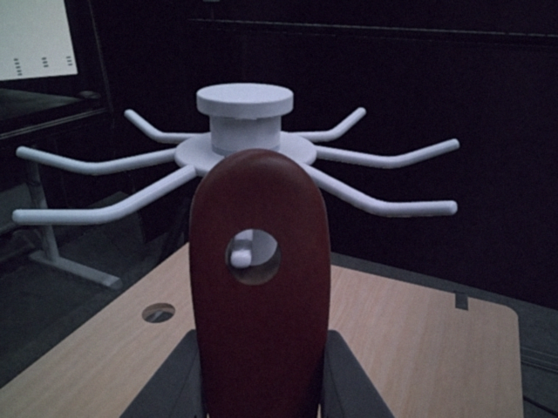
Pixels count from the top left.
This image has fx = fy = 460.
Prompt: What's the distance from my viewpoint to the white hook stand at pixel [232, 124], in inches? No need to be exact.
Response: 5

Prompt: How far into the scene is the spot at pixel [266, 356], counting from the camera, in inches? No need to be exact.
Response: 3

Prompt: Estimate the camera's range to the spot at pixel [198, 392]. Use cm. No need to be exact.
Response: 8

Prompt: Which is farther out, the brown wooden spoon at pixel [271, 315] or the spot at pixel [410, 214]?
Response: spot at pixel [410, 214]

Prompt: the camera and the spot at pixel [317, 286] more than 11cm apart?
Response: No

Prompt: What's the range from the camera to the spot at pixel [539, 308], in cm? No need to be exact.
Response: 176

